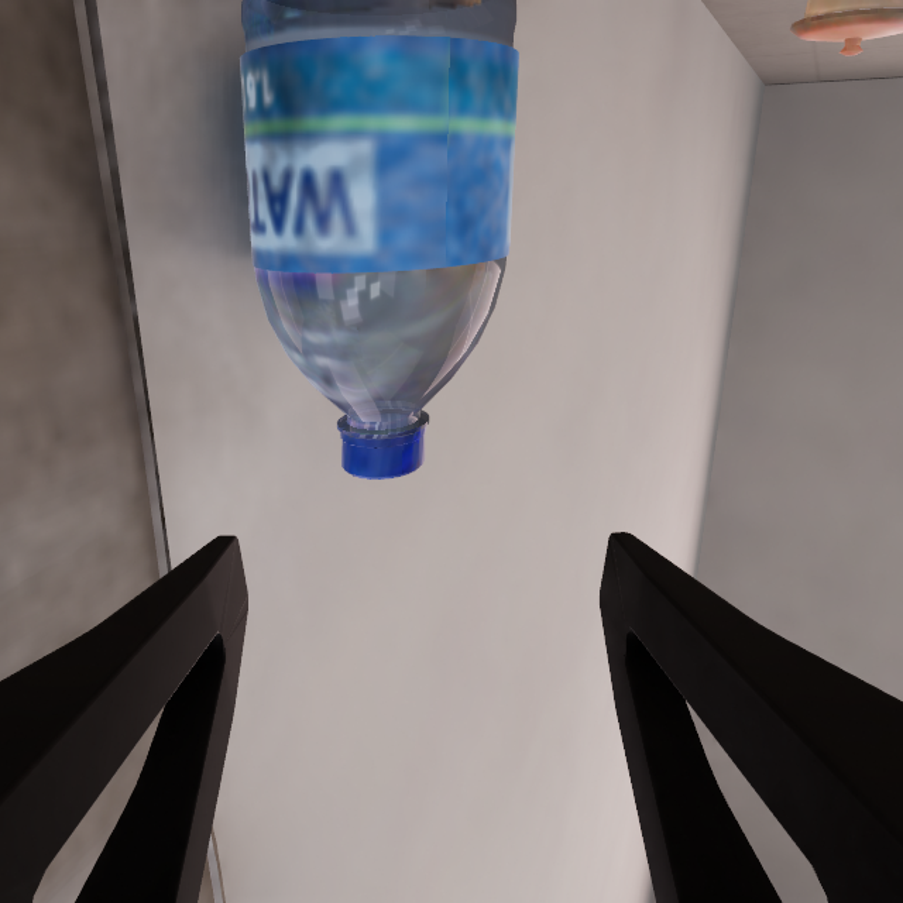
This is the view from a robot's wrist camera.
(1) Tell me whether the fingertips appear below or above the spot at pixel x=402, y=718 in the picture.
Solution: The fingertips appear above the spot at pixel x=402, y=718 in the picture.
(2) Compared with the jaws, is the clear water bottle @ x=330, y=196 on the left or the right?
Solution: That's left.
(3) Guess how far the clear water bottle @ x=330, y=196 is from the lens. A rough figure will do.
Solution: Somewhere near 22 cm.
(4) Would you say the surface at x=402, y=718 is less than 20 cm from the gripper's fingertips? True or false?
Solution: False.
